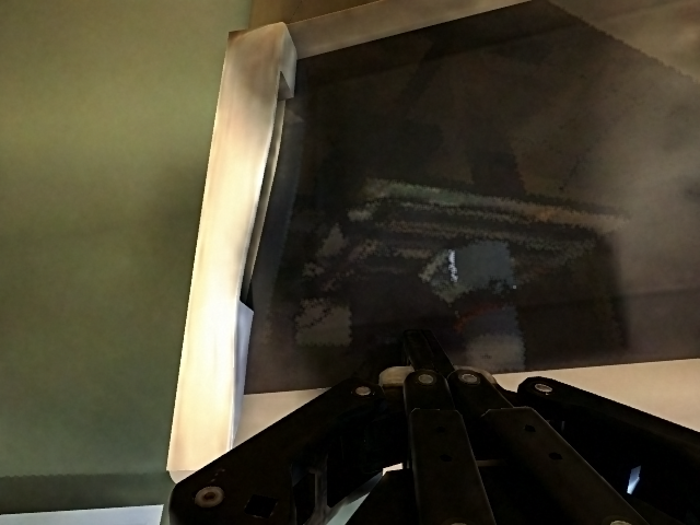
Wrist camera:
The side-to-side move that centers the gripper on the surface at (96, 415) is 27cm left.
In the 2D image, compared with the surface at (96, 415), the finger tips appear higher.
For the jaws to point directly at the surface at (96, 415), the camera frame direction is down.
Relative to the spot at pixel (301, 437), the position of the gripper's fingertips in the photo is higher.
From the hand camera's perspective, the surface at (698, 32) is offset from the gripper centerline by 13cm up.
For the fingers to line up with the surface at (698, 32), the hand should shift 14cm right.
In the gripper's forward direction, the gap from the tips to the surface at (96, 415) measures 25cm.
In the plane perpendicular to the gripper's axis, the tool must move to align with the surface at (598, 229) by 8cm right and 4cm up.
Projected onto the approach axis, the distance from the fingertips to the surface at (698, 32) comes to 6cm.
